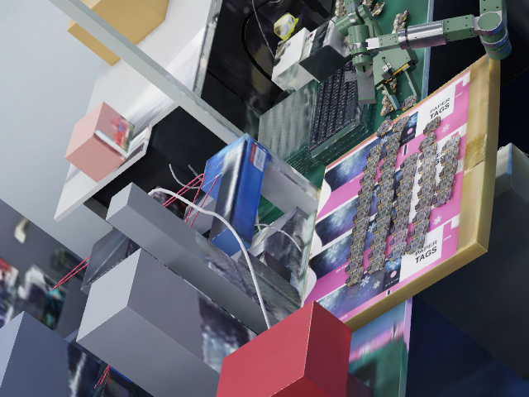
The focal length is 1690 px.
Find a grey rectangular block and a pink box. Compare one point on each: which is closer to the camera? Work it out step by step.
Grey rectangular block: at (169, 236), depth ≈ 419.9 cm
Pink box: at (110, 135), depth ≈ 480.3 cm
Comparison: 419.9 < 480.3
Answer: grey rectangular block
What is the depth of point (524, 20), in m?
5.912
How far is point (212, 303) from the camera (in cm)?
419.9
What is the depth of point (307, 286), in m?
4.420
